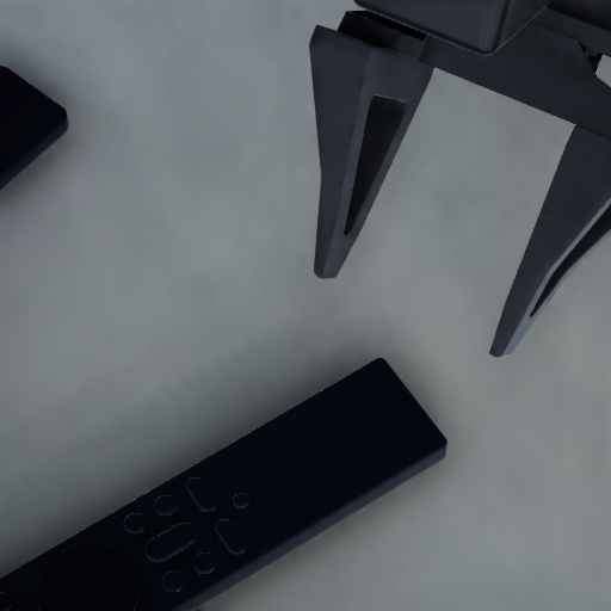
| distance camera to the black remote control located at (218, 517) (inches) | 23.6 |
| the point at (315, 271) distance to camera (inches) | 23.8 |
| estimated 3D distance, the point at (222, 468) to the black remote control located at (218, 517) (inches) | 0.7 |
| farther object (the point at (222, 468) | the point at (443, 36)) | point at (222, 468) |
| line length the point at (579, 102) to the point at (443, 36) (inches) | 2.9 |
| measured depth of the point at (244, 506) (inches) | 23.6 |
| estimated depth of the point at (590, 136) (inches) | 21.6 |
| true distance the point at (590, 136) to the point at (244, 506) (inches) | 6.1 |
